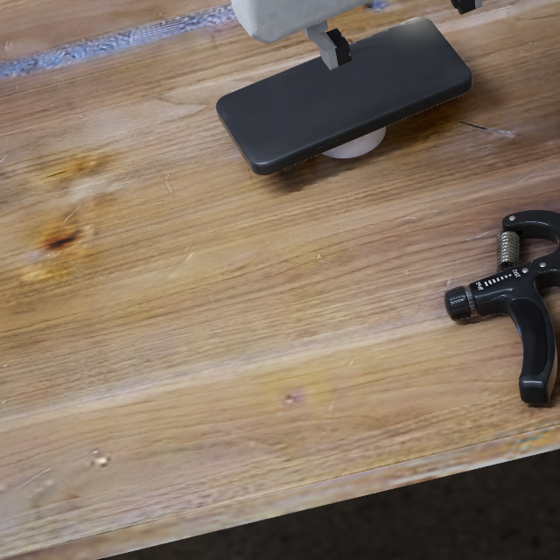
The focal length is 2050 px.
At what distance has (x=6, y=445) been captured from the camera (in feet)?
4.256

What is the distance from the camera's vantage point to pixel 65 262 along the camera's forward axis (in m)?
1.403

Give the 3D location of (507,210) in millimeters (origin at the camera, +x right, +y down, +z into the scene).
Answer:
(151, -46, 1365)

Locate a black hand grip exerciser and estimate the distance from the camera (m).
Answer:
(521, 299), 1.279 m

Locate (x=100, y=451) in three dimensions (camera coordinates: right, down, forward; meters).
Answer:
(-0.113, 0.107, 1.281)

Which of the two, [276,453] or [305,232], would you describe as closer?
[276,453]

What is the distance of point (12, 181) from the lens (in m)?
1.469

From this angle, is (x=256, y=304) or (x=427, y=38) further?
(x=427, y=38)

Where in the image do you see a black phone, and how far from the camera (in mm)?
(325,98), 1416 mm

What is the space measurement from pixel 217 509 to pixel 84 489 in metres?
0.087

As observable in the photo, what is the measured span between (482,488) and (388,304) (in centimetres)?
100.8

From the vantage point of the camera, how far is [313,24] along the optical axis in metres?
1.242

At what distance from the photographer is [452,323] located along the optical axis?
130.4 centimetres

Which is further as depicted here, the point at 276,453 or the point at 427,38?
the point at 427,38

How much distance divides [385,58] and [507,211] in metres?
0.152

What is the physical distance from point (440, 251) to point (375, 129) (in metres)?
0.106

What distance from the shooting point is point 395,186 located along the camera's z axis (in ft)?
4.588

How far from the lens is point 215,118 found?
147.9 cm

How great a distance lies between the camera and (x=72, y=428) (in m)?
1.298
